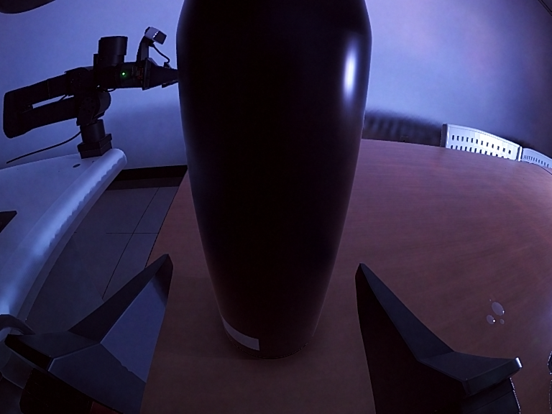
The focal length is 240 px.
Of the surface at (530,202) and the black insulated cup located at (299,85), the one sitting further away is the surface at (530,202).
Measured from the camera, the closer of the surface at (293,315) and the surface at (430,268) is the surface at (293,315).
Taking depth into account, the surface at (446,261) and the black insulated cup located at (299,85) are 24.4 cm apart.
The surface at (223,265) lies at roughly 9.0 cm from the camera.
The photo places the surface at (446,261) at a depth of 20.3 cm.
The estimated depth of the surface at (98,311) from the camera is 6.6 cm.
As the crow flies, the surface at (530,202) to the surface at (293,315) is 60.2 cm.
